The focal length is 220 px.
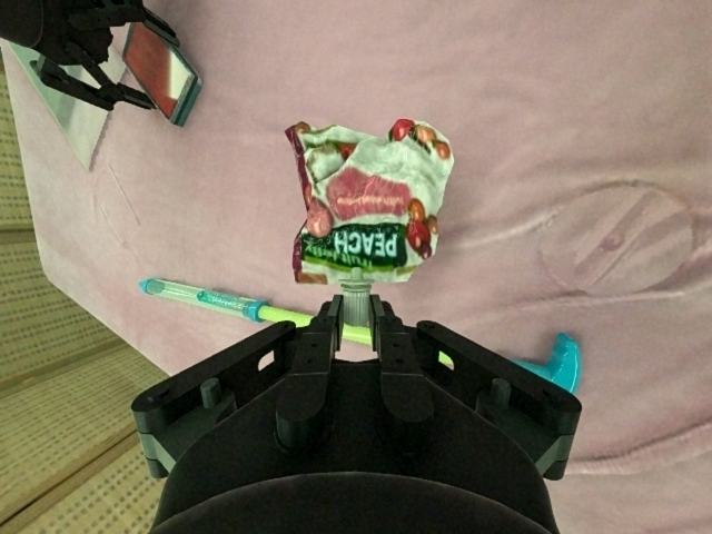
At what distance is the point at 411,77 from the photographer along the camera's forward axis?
205mm

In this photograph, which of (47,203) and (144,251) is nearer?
(144,251)

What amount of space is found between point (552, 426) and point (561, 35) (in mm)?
264

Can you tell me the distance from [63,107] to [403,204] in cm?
68.9

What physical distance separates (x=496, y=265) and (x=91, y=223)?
30.26 inches

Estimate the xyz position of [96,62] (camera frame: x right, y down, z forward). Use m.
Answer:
(-0.302, -0.237, 0.253)

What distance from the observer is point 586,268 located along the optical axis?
0.614 ft

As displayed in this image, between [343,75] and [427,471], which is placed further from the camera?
[343,75]

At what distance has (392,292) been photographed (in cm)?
25.6

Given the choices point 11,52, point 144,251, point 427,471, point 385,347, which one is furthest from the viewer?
point 11,52

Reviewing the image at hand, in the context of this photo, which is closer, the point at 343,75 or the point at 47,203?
the point at 343,75

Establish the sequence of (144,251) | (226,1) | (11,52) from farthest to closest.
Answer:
1. (11,52)
2. (144,251)
3. (226,1)

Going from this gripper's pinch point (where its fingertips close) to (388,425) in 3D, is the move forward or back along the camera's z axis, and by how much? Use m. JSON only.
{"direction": "back", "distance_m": 0.098}

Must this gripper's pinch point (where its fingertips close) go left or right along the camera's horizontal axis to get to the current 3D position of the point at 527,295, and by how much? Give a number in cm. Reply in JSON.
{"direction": "right", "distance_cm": 16.3}

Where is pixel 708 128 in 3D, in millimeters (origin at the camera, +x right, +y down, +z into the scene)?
(241, -95, 149)

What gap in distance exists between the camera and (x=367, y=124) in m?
0.23

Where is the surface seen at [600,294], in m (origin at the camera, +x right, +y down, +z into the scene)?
(0.210, 0.023, 0.187)

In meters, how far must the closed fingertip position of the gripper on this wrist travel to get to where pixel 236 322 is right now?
0.30

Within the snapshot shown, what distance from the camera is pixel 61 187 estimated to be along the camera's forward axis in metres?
0.49

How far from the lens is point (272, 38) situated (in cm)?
24.6

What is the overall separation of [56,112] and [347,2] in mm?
598

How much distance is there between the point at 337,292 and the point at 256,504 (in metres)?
0.26

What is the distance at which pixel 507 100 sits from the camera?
0.602 feet

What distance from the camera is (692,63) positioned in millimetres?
146

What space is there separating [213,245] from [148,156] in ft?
0.62

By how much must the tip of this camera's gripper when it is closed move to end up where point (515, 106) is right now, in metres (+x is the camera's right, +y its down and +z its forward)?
(0.134, -0.165, 0.033)

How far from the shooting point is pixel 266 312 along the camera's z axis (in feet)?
1.00
